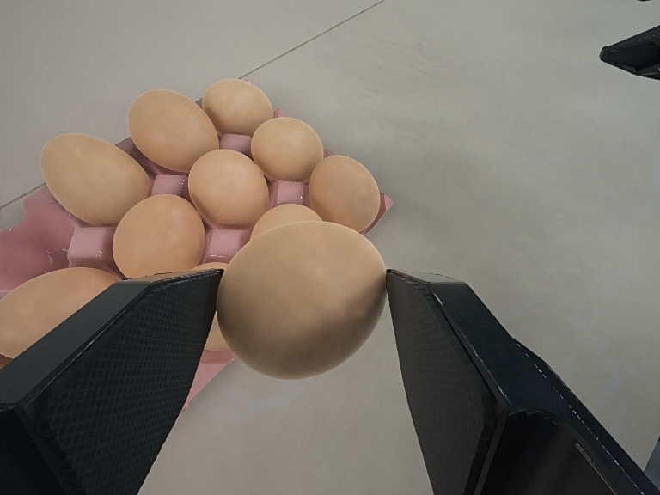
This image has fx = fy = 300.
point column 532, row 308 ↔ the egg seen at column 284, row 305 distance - 21 cm
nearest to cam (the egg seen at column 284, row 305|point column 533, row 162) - the egg seen at column 284, row 305
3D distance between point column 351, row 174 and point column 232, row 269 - 11 cm
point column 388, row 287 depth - 8 cm
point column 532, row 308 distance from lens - 21 cm
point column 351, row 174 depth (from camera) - 16 cm
